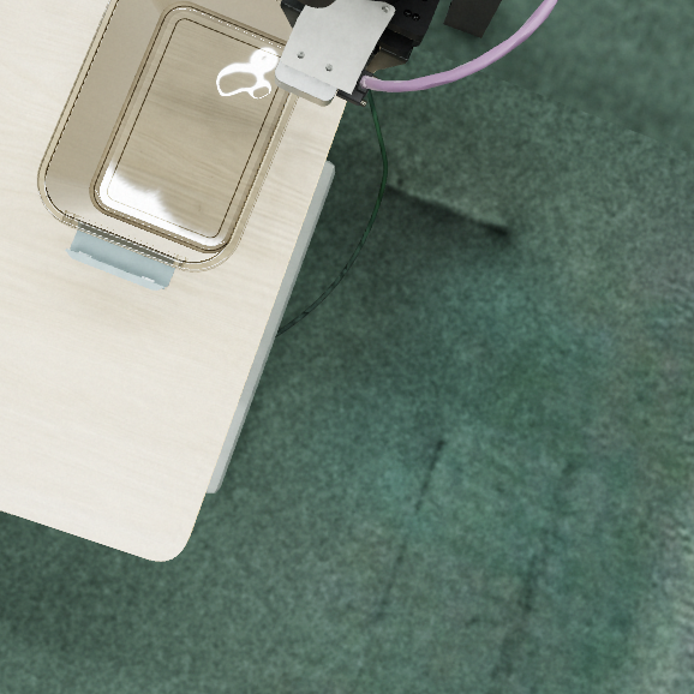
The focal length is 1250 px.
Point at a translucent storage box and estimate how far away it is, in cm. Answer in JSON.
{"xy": [196, 70], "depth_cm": 109.2}
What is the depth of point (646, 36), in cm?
173.6
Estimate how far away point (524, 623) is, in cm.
168.8
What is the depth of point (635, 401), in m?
1.714
